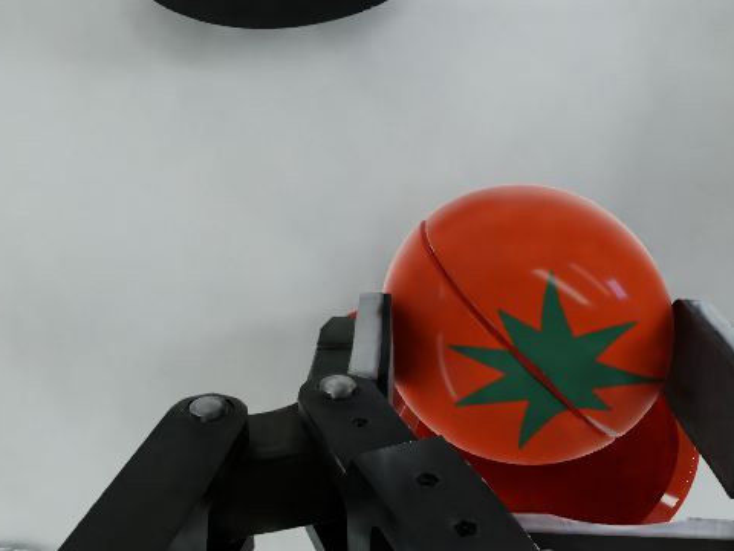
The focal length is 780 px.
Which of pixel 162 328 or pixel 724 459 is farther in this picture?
pixel 162 328

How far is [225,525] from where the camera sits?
0.113 m

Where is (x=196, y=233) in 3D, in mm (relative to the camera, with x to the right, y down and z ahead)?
(-65, -16, 300)

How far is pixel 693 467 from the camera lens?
0.236m

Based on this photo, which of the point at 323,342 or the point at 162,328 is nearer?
the point at 323,342

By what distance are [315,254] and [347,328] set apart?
0.504 ft

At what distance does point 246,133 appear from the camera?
0.285 m

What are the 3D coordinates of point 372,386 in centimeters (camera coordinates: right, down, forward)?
(0.1, 1.7, 12.0)

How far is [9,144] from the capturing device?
28.9 cm

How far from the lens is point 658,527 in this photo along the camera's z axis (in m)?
0.094

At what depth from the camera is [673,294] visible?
303 millimetres

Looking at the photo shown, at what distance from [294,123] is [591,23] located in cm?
10.7

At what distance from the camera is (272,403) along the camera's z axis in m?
0.327

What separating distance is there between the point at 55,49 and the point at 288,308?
127mm

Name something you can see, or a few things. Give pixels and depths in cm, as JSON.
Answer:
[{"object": "red tomato", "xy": [558, 355], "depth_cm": 14.8}]

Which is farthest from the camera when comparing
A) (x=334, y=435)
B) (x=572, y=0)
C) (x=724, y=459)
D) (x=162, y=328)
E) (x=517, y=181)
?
(x=162, y=328)

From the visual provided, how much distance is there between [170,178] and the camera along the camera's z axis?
0.958 feet

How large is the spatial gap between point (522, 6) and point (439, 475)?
0.698 feet
